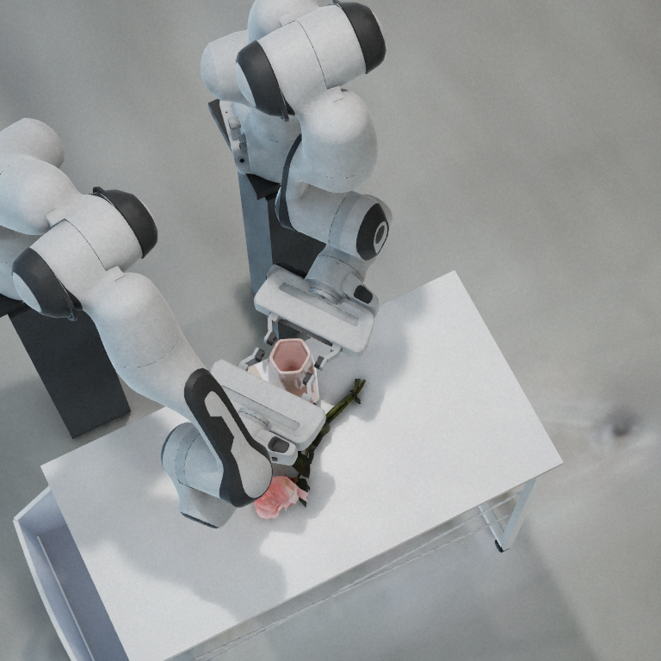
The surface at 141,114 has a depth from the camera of 392 centimeters.
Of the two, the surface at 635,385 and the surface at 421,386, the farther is the surface at 635,385.
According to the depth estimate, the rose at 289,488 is 279 centimeters from the camera.
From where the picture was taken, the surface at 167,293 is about 376 centimeters away.
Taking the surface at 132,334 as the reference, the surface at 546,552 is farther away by 123 centimeters.
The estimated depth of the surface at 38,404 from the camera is 368 centimeters.
